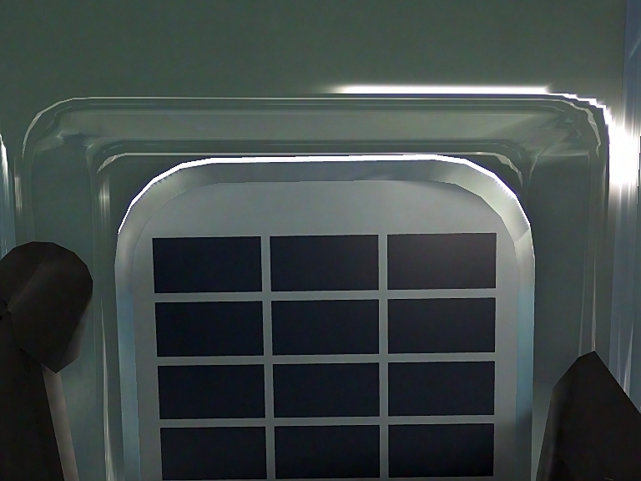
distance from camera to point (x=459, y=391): 3.5 inches
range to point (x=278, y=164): 3.4 inches
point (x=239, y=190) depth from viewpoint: 3.4 inches
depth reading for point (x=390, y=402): 3.5 inches
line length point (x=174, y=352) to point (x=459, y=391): 1.4 inches
